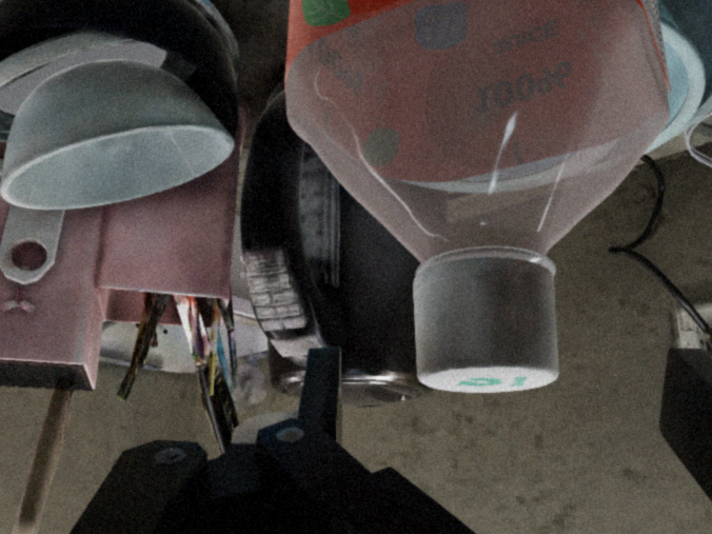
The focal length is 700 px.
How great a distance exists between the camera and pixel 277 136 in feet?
1.469

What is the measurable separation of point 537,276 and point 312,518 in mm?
77

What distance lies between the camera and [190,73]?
50.5 cm

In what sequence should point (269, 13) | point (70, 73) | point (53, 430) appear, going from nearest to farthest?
point (70, 73) < point (269, 13) < point (53, 430)

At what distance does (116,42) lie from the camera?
401 mm

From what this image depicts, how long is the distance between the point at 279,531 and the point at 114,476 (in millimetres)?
27

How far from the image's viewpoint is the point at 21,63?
1.275 feet

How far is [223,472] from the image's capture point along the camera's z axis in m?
0.115

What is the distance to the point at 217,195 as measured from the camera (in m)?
0.572

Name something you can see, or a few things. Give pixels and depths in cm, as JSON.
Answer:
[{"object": "pale bowl", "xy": [62, 150], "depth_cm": 39.3}]

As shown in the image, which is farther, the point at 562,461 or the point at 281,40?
the point at 562,461

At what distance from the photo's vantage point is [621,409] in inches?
24.73

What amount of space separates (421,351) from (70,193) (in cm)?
42.4

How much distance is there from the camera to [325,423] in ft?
0.410

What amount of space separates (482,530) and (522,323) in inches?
23.67

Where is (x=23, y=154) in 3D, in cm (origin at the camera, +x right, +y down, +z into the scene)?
(-18.9, -6.4, 40.4)

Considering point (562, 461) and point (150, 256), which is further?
point (562, 461)

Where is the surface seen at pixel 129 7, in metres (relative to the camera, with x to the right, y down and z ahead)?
(-0.129, -0.148, 0.405)
